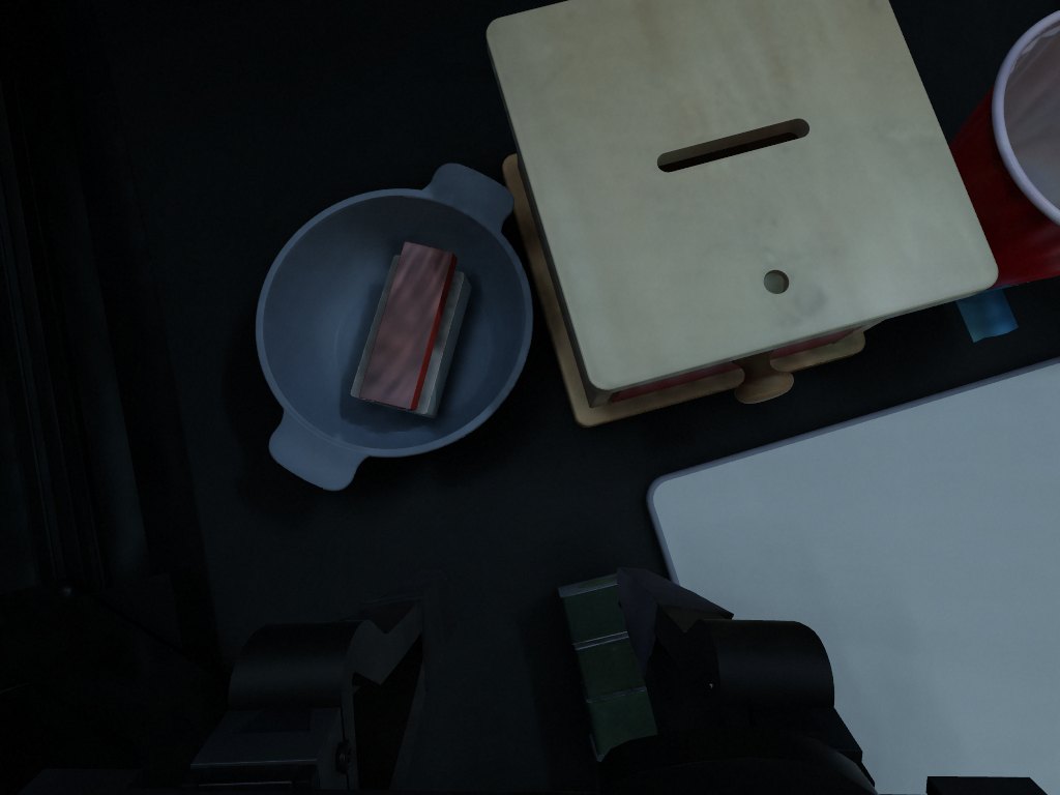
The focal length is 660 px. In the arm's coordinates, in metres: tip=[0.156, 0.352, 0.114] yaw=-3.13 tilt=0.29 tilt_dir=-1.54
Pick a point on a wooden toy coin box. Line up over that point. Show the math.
Wooden toy coin box: pixel (638, 131)
Where the gripper would land: (535, 558)
Offset right in the picture ≈ 0.038 m
Offset up in the picture ≈ 0.160 m
Picture right, in the arm's axes = (cos(yaw), sin(yaw)) = (cos(-3.13), sin(-3.13)) = (-1.000, -0.012)
Picture up, in the arm's axes = (-sin(yaw), cos(yaw)) = (0.012, -1.000)
Move = offset right × picture right + offset up × picture up = 0.038 × (-1.000, -0.012) + 0.160 × (0.012, -1.000) = (-0.036, -0.160) m
New position = tip + move = (0.156, 0.352) + (-0.036, -0.160) = (0.120, 0.192) m
Distance to move = √((-0.036)² + (-0.160)²) = 0.164 m
Lined up already (within 0.02 m)? 0.164 ≥ 0.02, so no
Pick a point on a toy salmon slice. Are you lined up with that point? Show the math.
Toy salmon slice: pixel (416, 341)
Where the gripper would land: (535, 558)
Offset right in the picture ≈ -0.053 m
Offset up in the picture ≈ 0.099 m
Picture right, in the arm's axes = (cos(yaw), sin(yaw)) = (cos(-3.13), sin(-3.13)) = (-1.000, -0.012)
Picture up, in the arm's axes = (-sin(yaw), cos(yaw)) = (0.012, -1.000)
Move = offset right × picture right + offset up × picture up = -0.053 × (-1.000, -0.012) + 0.099 × (0.012, -1.000) = (0.054, -0.098) m
New position = tip + move = (0.156, 0.352) + (0.054, -0.098) = (0.210, 0.254) m
Distance to move = √(0.054² + (-0.098)²) = 0.112 m
Lined up (within 0.02 m)? 0.112 ≥ 0.02, so no
